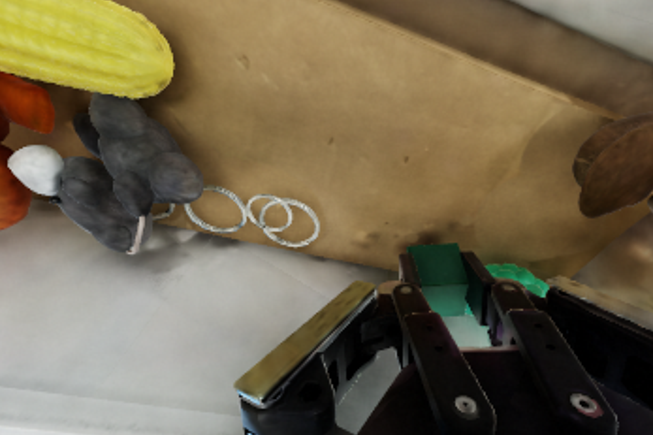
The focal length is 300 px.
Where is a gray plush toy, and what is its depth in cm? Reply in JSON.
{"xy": [121, 125], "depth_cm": 11.2}
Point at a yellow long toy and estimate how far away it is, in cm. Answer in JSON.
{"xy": [55, 44], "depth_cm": 8.8}
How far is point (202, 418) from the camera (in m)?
0.10
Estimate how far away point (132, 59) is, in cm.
9.4
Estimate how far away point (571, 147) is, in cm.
14.0
